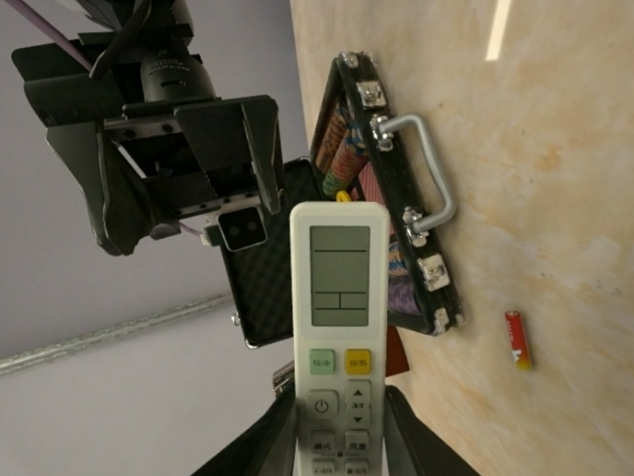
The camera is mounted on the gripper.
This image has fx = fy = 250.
left or right for the red battery at pixel column 519, row 357
Answer:
Right
What depth would a depth sensor at the camera report for the red battery at pixel column 519, row 357?
Answer:
18.4 cm
